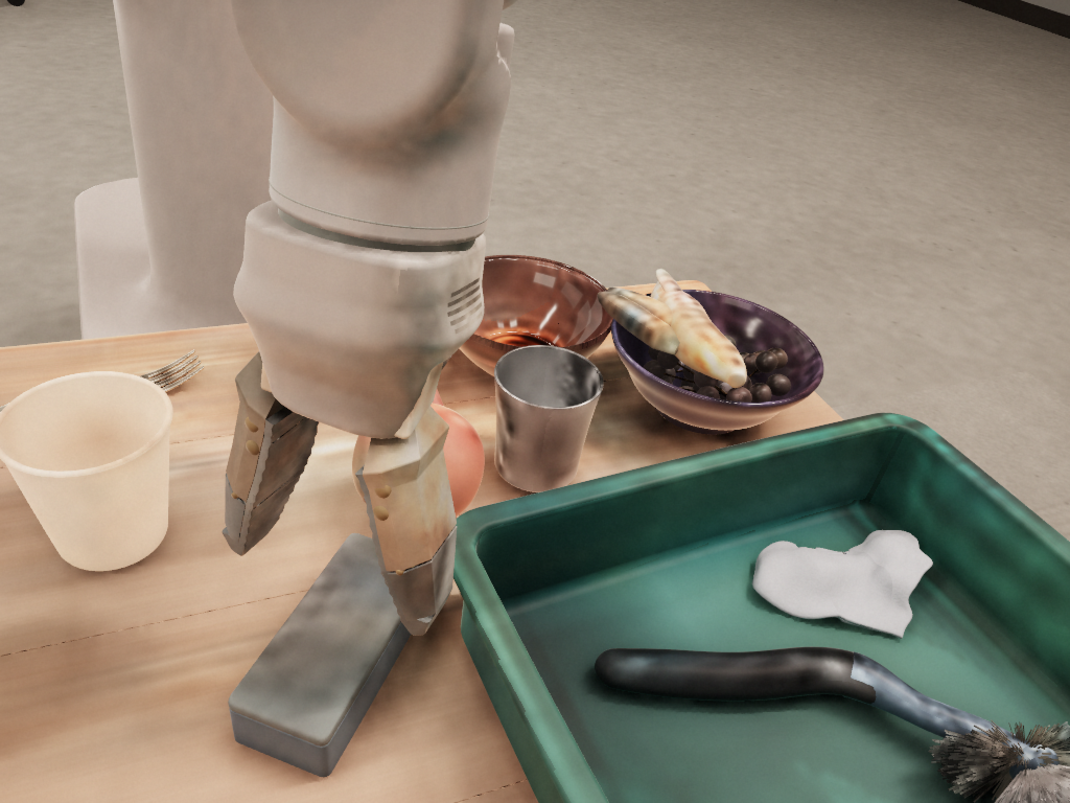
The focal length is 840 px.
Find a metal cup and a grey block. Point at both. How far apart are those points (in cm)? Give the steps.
Metal cup: at (544, 418), depth ≈ 53.6 cm
Grey block: at (356, 625), depth ≈ 43.8 cm
Difference in the image plane ≈ 14.5 cm
Depth difference = 53.6 - 43.8 = 9.8 cm
Straight-line distance = sqrt(difference in the image plane^2 + depth difference^2) = sqrt(14.5^2 + 9.8^2) = 17.5 cm
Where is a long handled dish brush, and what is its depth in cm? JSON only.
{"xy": [654, 671], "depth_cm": 44.8}
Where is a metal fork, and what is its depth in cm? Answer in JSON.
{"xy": [175, 370], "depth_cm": 63.3}
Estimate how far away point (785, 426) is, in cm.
67.9
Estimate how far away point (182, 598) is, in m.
0.480
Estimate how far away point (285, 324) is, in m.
0.307
